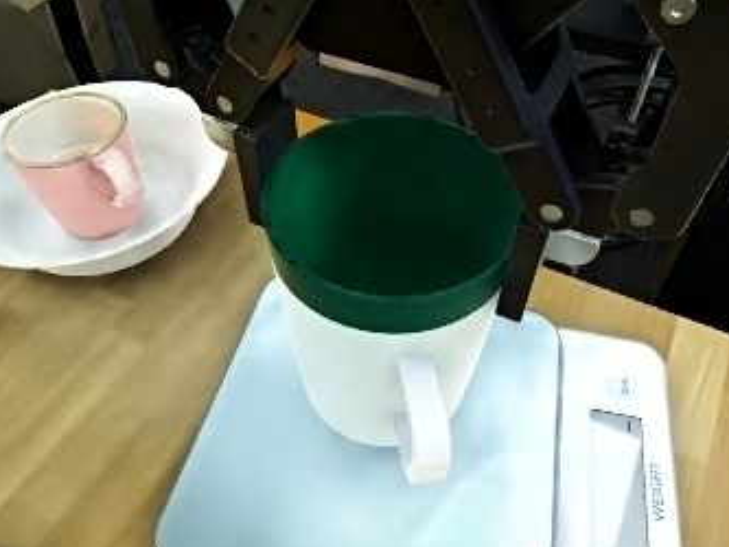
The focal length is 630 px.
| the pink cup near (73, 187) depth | 0.333 meters. |
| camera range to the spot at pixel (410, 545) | 0.240 meters. |
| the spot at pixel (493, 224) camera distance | 0.200 meters. |
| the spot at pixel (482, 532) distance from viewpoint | 0.242 meters. |
